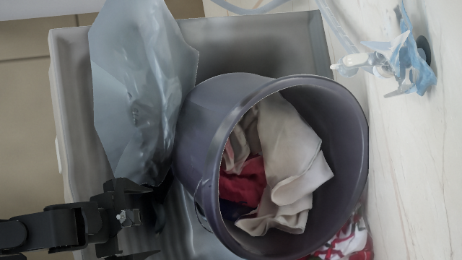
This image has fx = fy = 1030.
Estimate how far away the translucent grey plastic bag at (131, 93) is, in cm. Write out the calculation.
Real size: about 16.2 cm
Opposite edges: (93, 93), (187, 93)
Size in the image = 187 - 93 = 94 px
Depth = focal length * real size / size in the image = 1030 * 16.2 / 94 = 177.5 cm
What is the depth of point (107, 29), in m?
1.792
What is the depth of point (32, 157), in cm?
263.2
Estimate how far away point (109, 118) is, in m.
1.775
